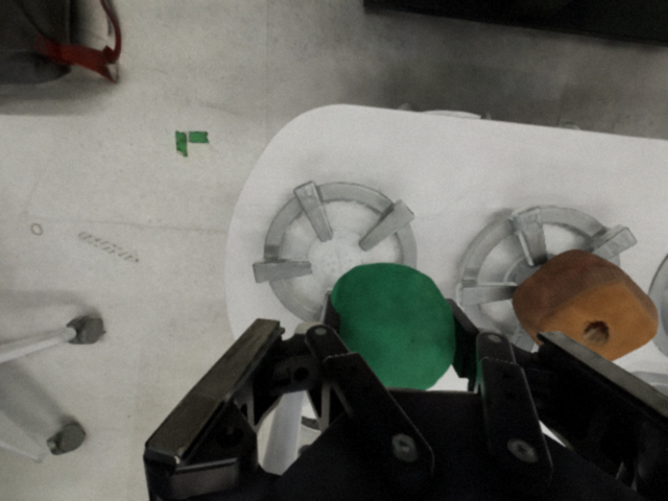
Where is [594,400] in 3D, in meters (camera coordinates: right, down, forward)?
(0.087, 0.050, 0.105)

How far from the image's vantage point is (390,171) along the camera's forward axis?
25.8 cm

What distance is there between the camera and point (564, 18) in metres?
0.58

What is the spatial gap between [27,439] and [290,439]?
0.98 m

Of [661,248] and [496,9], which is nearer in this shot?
[661,248]

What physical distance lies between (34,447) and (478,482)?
117.8 cm

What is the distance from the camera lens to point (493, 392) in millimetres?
86

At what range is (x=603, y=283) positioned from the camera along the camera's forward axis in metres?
0.20

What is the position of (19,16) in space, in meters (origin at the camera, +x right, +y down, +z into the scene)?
(-0.491, -0.366, 0.491)

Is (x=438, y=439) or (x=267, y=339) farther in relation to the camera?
(x=267, y=339)

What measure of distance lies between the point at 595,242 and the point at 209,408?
296 mm

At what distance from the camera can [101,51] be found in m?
0.62

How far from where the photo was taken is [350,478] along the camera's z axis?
6.7cm

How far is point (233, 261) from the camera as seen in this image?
0.928 feet

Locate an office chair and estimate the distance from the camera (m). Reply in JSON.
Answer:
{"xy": [8, 437], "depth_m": 0.769}

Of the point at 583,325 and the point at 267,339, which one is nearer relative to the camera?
the point at 267,339

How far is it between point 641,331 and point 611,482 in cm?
18.4

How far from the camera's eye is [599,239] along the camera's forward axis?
247 millimetres
